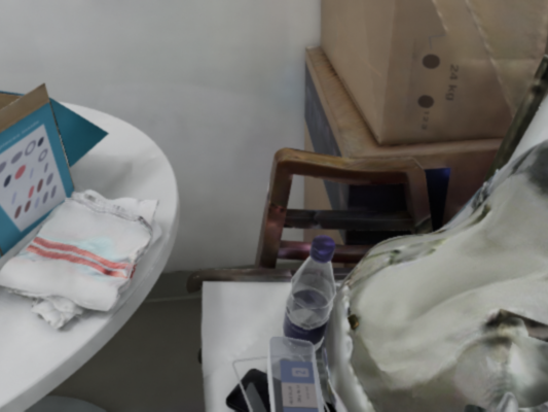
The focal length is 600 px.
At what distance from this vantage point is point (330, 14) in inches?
49.95

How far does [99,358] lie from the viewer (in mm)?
1635

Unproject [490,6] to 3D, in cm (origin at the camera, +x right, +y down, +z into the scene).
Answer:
(32.0, -29.4, 87.2)

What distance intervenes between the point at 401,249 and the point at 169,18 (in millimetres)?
873

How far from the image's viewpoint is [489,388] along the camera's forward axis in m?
0.610

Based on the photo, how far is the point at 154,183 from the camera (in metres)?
0.936

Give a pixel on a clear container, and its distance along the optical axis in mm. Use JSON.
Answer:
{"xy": [291, 373], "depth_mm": 748}

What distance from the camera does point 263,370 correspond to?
33.72 inches

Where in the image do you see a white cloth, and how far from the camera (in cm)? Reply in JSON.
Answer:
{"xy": [57, 312], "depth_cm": 68.4}

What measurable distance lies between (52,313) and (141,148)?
1.368ft

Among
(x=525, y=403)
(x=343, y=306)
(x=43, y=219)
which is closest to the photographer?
(x=525, y=403)

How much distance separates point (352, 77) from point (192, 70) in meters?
0.462

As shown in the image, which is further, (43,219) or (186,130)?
(186,130)

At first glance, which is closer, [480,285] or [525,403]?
[525,403]

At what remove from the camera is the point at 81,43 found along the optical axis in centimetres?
138.1

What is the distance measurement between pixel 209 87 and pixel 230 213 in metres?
0.378

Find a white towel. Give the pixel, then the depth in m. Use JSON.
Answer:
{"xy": [101, 236], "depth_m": 0.760}

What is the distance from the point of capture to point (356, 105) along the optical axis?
112.7 cm

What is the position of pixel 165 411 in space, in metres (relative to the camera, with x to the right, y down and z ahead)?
(-0.269, 0.507, 1.485)

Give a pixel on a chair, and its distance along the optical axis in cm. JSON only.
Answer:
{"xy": [399, 173], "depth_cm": 92.3}

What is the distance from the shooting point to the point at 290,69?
145.7cm
